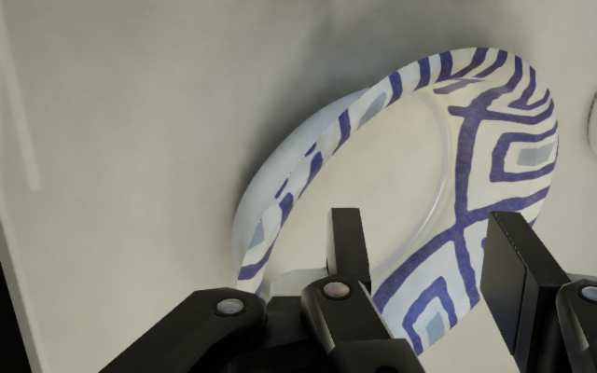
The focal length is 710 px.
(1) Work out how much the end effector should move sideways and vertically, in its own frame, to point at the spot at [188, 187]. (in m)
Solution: left 0.065 m, down 0.011 m
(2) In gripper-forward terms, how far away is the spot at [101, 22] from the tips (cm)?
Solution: 4.1 cm
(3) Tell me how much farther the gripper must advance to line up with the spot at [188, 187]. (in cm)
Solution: 6.9 cm
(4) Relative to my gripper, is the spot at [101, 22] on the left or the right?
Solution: left
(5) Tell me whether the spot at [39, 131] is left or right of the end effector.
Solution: left
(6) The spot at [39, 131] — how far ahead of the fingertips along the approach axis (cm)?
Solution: 3.7 cm
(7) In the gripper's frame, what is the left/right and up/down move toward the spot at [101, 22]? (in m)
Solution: left 0.081 m, up 0.048 m
